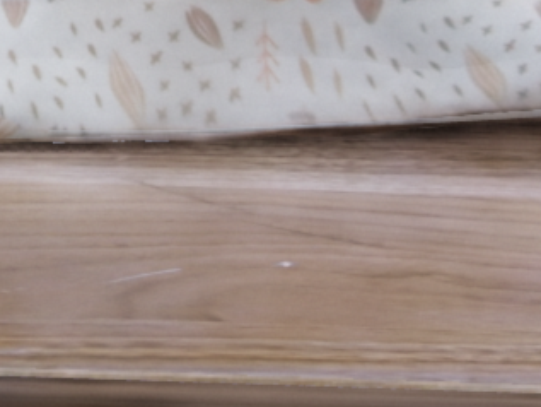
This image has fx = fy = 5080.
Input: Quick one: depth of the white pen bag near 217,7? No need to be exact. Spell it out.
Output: Five feet.
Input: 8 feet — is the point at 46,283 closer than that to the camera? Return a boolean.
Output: True
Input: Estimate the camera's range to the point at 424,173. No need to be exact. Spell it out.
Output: Five feet.
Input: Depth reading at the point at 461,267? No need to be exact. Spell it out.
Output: Five feet.
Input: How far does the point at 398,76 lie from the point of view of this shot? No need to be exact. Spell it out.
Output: Five feet.
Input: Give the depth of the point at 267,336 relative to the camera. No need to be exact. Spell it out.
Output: Five feet.
